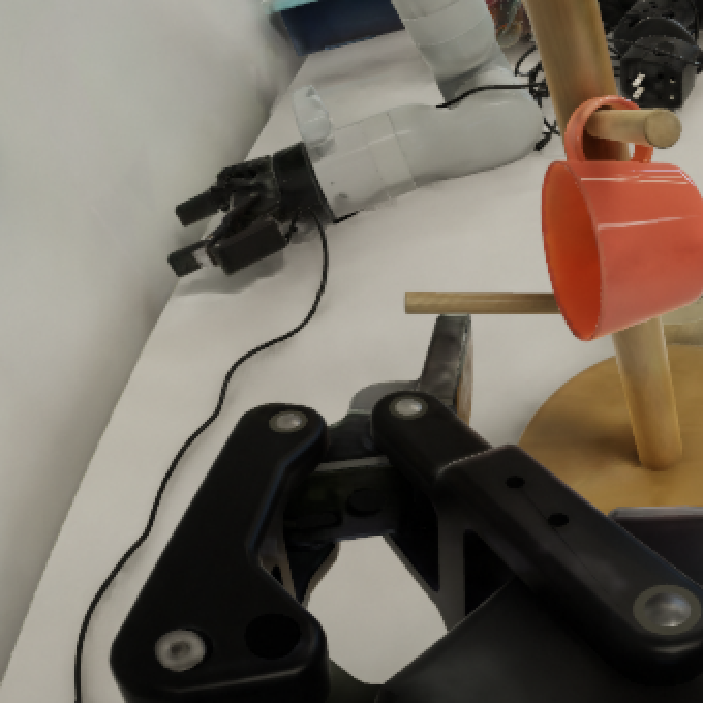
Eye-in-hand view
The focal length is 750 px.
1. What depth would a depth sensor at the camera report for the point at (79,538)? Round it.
51 centimetres
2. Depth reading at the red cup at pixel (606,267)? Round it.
20 centimetres
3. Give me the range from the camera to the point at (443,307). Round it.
29 centimetres
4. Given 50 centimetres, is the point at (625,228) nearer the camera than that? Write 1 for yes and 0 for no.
1
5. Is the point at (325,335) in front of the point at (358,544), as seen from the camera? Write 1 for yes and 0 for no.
0
